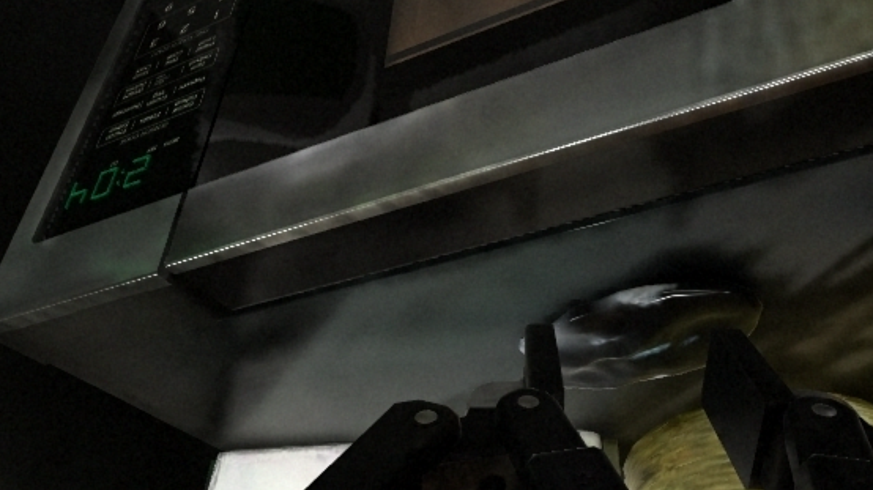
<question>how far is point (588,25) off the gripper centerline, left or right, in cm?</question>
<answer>left 0.7</answer>
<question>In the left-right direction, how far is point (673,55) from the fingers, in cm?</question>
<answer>right 1.3</answer>
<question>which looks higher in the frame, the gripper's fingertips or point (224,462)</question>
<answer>the gripper's fingertips</answer>
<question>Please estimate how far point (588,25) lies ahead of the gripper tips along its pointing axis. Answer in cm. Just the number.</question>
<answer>7.3</answer>
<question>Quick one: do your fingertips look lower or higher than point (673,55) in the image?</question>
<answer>lower</answer>
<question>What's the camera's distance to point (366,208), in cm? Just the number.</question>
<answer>20.7</answer>
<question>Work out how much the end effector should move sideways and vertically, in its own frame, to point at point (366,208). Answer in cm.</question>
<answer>left 7.3, then up 2.5</answer>
